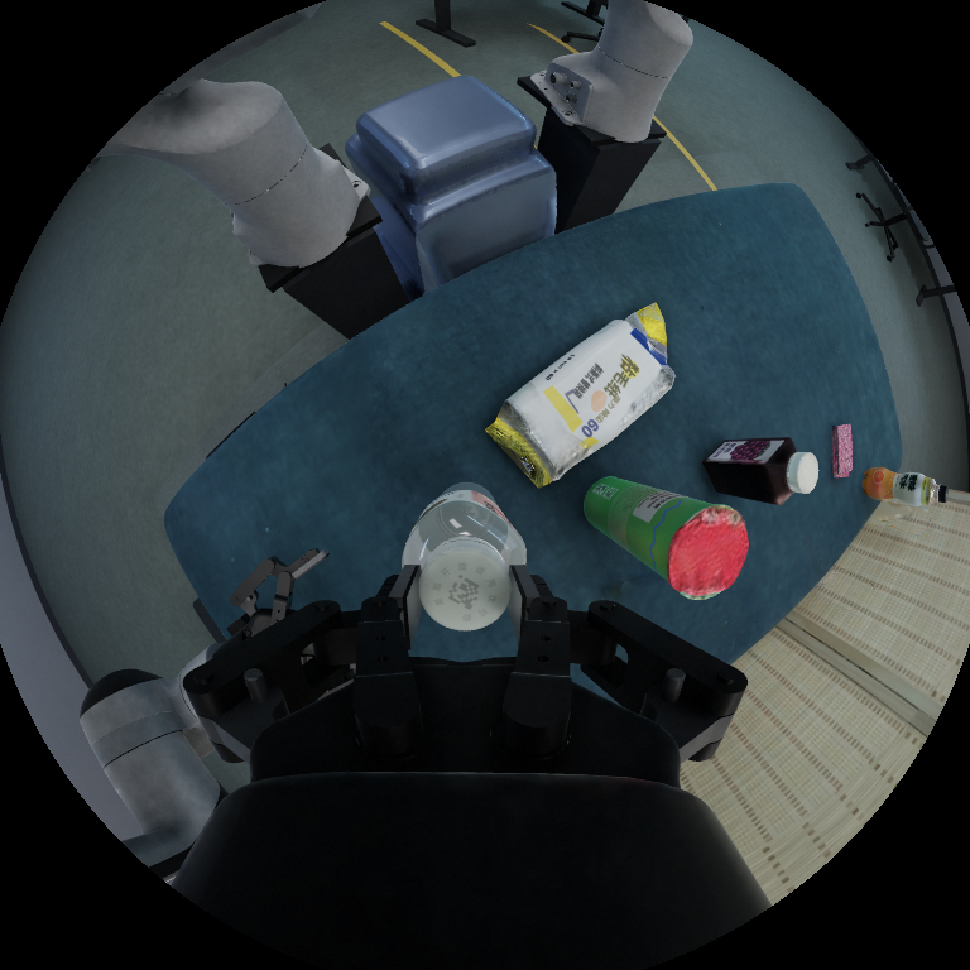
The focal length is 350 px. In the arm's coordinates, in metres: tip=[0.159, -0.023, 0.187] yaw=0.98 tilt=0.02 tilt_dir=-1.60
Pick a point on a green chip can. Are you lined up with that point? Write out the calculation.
Green chip can: pixel (635, 517)
Where the gripper would land: (469, 510)
Error right in the picture: about 0.134 m
Error up in the picture: about 0.005 m
Picture right, in the arm's axes = (cos(yaw), sin(yaw)) = (cos(0.98), sin(0.98)) = (0.557, 0.830)
Picture up, in the arm's axes = (-sin(yaw), cos(yaw)) = (-0.830, 0.557)
Move = error right * picture right + error up * picture up = 0.134 * (0.557, 0.830) + 0.005 * (-0.830, 0.557) = (0.070, 0.114) m
New position = tip + move = (0.159, -0.023) + (0.070, 0.114) = (0.229, 0.091) m
Distance to move = sqrt(0.070^2 + 0.114^2) = 0.134 m
Lined up (within 0.02 m)? 0.134 >= 0.02, so no
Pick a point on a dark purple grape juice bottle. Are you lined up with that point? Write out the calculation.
Dark purple grape juice bottle: pixel (760, 469)
Where the gripper would land: (469, 510)
Error right in the picture: about 0.294 m
Error up in the picture: about 0.046 m
Picture right, in the arm's axes = (cos(yaw), sin(yaw)) = (cos(0.98), sin(0.98)) = (0.557, 0.830)
Picture up, in the arm's axes = (-sin(yaw), cos(yaw)) = (-0.830, 0.557)
Move = error right * picture right + error up * picture up = 0.294 * (0.557, 0.830) + 0.046 * (-0.830, 0.557) = (0.126, 0.270) m
New position = tip + move = (0.159, -0.023) + (0.126, 0.270) = (0.285, 0.247) m
Distance to move = sqrt(0.126^2 + 0.270^2) = 0.298 m
Lined up (within 0.02 m)? 0.298 >= 0.02, so no
